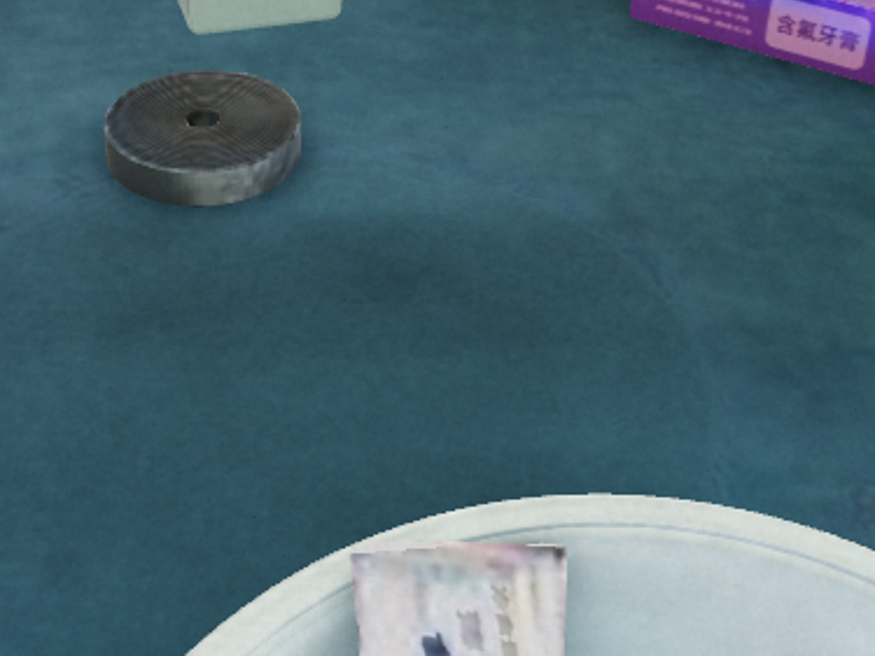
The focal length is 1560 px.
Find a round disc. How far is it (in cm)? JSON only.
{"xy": [248, 143], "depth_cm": 67.0}
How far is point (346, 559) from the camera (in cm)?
38.6
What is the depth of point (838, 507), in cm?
52.6
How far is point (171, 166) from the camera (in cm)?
65.3
